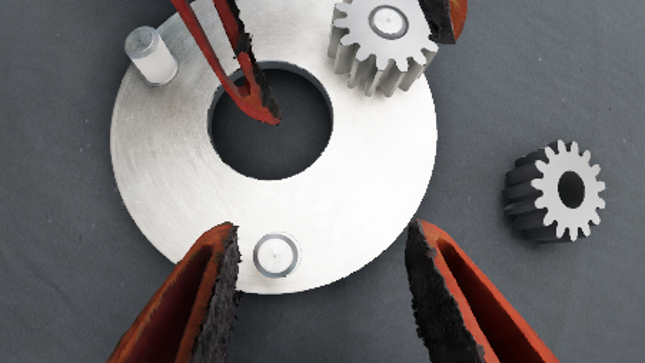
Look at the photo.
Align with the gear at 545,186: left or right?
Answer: right
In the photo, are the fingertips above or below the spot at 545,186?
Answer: below
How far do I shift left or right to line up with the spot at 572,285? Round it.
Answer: 12 cm right
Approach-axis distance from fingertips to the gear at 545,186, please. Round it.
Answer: 4 cm
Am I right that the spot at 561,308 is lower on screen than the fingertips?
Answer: yes
